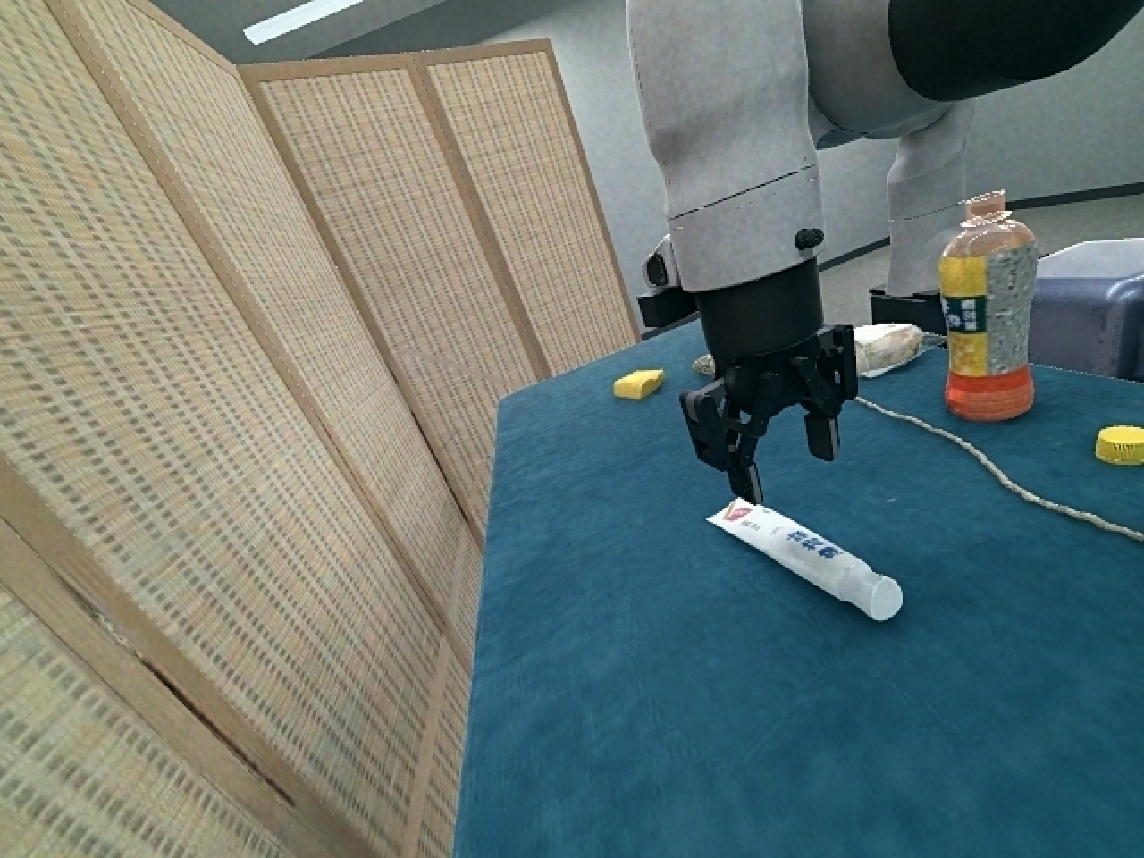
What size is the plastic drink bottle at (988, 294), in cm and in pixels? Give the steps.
Actual span ≈ 22.0 cm
Edges: (988, 193), (988, 421)
Span in the image = 421 - 193 = 228 px
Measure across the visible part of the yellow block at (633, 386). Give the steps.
Actual span ≈ 9.8 cm
Edges: (615, 389), (661, 382)
Span in the image = sqrt((661 - 615)^2 + (389 - 382)^2) = 47 px
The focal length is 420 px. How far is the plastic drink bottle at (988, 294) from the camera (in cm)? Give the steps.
Distance from the camera = focal length * actual span / span in the image = 420 * 22.0 / 228 = 40.5 cm
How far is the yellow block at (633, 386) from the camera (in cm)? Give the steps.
Distance from the camera = focal length * actual span / span in the image = 420 * 9.8 / 47 = 87.6 cm
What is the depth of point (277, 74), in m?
1.047
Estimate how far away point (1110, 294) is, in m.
0.548
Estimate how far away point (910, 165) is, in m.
0.751
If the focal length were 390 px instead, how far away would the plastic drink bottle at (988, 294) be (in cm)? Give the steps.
Distance from the camera = focal length * actual span / span in the image = 390 * 22.0 / 228 = 37.6 cm
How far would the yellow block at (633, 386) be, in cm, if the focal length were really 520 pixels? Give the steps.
Distance from the camera = focal length * actual span / span in the image = 520 * 9.8 / 47 = 108.4 cm
